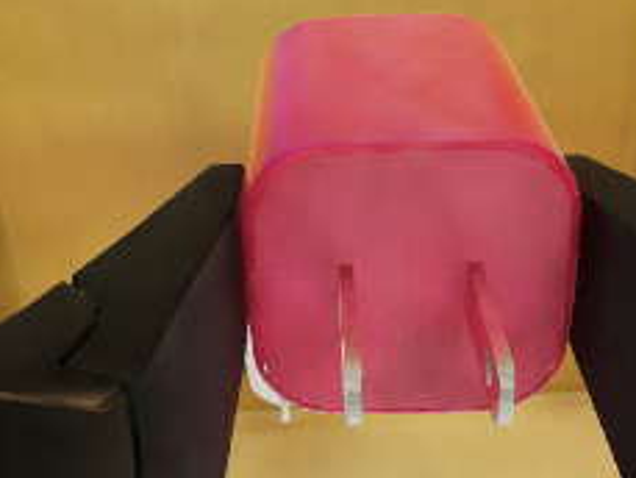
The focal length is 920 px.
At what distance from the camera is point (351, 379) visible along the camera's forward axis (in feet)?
0.260

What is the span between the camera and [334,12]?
19.2cm

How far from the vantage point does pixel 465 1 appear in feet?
0.632

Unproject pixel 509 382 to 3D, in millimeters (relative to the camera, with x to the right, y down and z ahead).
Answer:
(16, 12, 79)

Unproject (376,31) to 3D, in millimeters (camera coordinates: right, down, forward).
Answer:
(7, -25, 111)

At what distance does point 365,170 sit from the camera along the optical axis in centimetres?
8.7

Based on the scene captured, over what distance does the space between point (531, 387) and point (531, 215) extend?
0.069 ft

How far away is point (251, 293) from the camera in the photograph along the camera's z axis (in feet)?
0.309

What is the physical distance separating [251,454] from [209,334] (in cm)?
16.4

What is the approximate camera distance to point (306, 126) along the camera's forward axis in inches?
3.51

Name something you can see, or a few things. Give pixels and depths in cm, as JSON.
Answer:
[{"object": "pink red adapter", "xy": [381, 168], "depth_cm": 8.7}]

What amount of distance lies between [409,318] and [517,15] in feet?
0.389

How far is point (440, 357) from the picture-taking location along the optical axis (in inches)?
3.88

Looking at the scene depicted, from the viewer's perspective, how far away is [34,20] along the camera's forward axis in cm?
18.9
